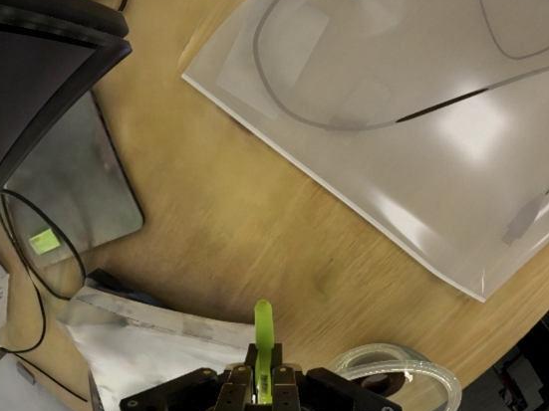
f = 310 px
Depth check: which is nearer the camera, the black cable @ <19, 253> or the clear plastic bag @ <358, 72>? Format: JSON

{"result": "clear plastic bag"}

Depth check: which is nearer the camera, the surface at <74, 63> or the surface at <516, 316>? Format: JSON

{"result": "surface at <74, 63>"}

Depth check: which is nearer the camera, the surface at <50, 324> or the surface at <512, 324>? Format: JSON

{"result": "surface at <512, 324>"}

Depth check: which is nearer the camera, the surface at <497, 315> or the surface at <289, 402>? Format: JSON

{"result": "surface at <289, 402>"}

